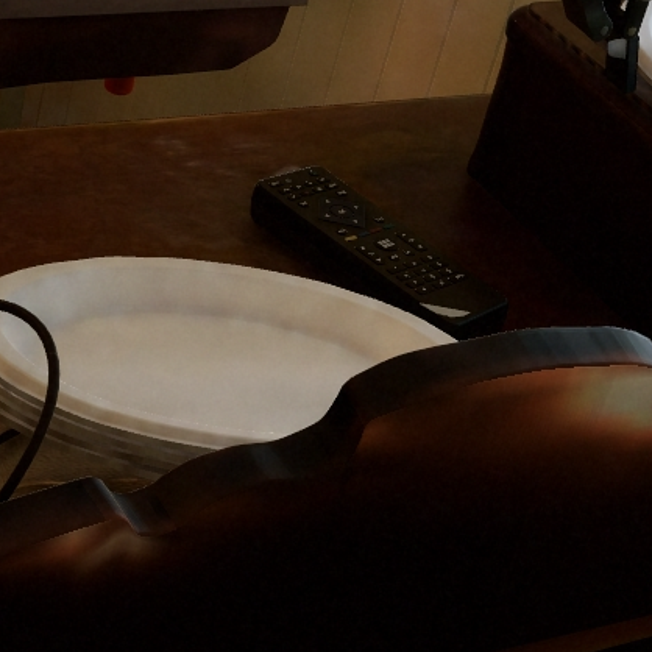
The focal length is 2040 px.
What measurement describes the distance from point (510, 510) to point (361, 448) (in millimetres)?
103

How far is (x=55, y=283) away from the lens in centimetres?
102.4

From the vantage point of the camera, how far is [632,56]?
3.662 ft

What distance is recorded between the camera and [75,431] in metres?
0.864

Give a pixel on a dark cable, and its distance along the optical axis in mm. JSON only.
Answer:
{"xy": [35, 445], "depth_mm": 767}

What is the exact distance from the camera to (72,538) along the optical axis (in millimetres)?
747

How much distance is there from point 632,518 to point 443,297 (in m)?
0.233

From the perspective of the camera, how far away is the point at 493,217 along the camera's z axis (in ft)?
4.133

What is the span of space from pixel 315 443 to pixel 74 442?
12.0 centimetres

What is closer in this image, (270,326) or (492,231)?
(270,326)

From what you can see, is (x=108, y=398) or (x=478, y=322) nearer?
(x=108, y=398)

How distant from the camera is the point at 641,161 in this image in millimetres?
1159

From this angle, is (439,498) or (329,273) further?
(329,273)

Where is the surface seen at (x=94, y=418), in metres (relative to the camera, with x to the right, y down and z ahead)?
(-0.097, 0.039, 0.862)

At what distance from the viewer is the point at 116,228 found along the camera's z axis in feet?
3.779

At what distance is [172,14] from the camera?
1539mm

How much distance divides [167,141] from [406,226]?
0.156 m

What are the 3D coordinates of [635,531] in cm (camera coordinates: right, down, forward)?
(14.1, 9.3, 92.9)
